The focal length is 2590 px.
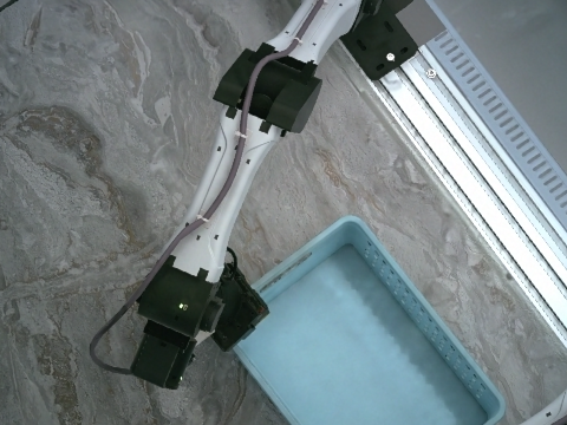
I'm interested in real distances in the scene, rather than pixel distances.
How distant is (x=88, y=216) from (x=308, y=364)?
31.6 centimetres

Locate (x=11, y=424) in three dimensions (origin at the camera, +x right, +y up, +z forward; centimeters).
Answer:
(-31.7, -24.7, 301.2)

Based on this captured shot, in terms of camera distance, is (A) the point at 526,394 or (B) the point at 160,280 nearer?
(B) the point at 160,280

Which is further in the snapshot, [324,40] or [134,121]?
[134,121]

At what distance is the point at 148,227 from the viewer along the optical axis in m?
3.063

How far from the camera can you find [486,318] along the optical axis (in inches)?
119.38

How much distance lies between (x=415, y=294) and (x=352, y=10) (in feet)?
1.089

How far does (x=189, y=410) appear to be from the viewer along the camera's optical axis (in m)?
3.013

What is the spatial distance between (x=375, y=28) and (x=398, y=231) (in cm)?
24.9

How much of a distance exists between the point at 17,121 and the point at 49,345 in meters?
0.276

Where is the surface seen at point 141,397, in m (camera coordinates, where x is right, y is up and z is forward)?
(-0.166, -0.215, 3.017)

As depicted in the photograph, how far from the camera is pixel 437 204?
3.064 m

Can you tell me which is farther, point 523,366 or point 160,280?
point 523,366

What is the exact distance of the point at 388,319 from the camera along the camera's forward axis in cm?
303.0

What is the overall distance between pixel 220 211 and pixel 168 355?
0.588ft

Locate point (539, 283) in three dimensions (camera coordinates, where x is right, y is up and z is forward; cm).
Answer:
(30.1, -8.4, 304.2)

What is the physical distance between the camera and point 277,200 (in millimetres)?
3068

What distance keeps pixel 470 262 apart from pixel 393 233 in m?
0.097

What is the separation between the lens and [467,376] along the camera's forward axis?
2.972m

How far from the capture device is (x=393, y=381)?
3.013 m

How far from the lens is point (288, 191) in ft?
10.073
